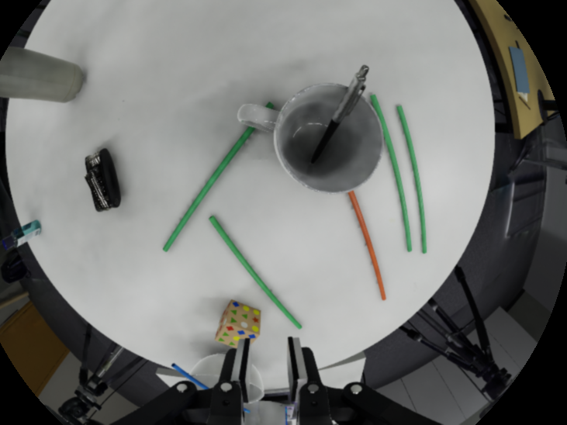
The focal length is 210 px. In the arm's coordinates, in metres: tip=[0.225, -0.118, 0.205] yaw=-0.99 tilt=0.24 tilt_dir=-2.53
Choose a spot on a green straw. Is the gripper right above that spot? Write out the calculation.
Green straw: at (199, 197)
Where the gripper would land: (268, 235)
Gap right in the picture ≈ -0.087 m
Gap up in the picture ≈ 0.056 m
Picture right, in the arm's axes = (cos(yaw), sin(yaw)) = (cos(-0.99), sin(-0.99)) = (0.549, -0.836)
Picture up, in the arm's axes = (-sin(yaw), cos(yaw)) = (0.836, 0.549)
Move = gap right · picture right + gap up · picture up = -0.087 · (0.549, -0.836) + 0.056 · (0.836, 0.549) = (-0.001, 0.103) m
Target = tip + move = (0.225, -0.118) + (-0.001, 0.103) = (0.224, -0.015) m
Length of the move = √((-0.001)² + 0.103²) = 0.103 m
Lined up (within 0.02 m)? 0.103 ≥ 0.02, so no
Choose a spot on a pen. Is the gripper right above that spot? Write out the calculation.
Pen: at (354, 89)
Where the gripper would land: (268, 235)
Gap right in the picture ≈ 0.064 m
Gap up in the picture ≈ 0.163 m
Picture right, in the arm's axes = (cos(yaw), sin(yaw)) = (cos(-0.99), sin(-0.99)) = (0.549, -0.836)
Picture up, in the arm's axes = (-sin(yaw), cos(yaw)) = (0.836, 0.549)
Move = gap right · picture right + gap up · picture up = 0.064 · (0.549, -0.836) + 0.163 · (0.836, 0.549) = (0.171, 0.036) m
Target = tip + move = (0.225, -0.118) + (0.171, 0.036) = (0.396, -0.082) m
Length of the move = √(0.171² + 0.036²) = 0.175 m
Lined up (within 0.02 m)? 0.175 ≥ 0.02, so no
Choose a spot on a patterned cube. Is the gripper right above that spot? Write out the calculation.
Patterned cube: at (239, 327)
Where the gripper would land: (268, 235)
Gap right in the picture ≈ -0.042 m
Gap up in the picture ≈ -0.123 m
Picture right, in the arm's axes = (cos(yaw), sin(yaw)) = (cos(-0.99), sin(-0.99)) = (0.549, -0.836)
Picture up, in the arm's axes = (-sin(yaw), cos(yaw)) = (0.836, 0.549)
Move = gap right · picture right + gap up · picture up = -0.042 · (0.549, -0.836) + (-0.123) · (0.836, 0.549) = (-0.126, -0.032) m
Target = tip + move = (0.225, -0.118) + (-0.126, -0.032) = (0.099, -0.150) m
Length of the move = √((-0.126)² + (-0.032)²) = 0.130 m
Lined up (within 0.02 m)? 0.130 ≥ 0.02, so no
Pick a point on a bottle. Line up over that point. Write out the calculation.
Bottle: at (60, 89)
Where the gripper would land: (268, 235)
Gap right in the picture ≈ -0.310 m
Gap up in the picture ≈ 0.235 m
Picture right, in the arm's axes = (cos(yaw), sin(yaw)) = (cos(-0.99), sin(-0.99)) = (0.549, -0.836)
Picture up, in the arm's axes = (-sin(yaw), cos(yaw)) = (0.836, 0.549)
Move = gap right · picture right + gap up · picture up = -0.310 · (0.549, -0.836) + 0.235 · (0.836, 0.549) = (0.026, 0.388) m
Target = tip + move = (0.225, -0.118) + (0.026, 0.388) = (0.251, 0.270) m
Length of the move = √(0.026² + 0.388²) = 0.389 m
Lined up before moving (within 0.02 m)? 0.389 ≥ 0.02, so no
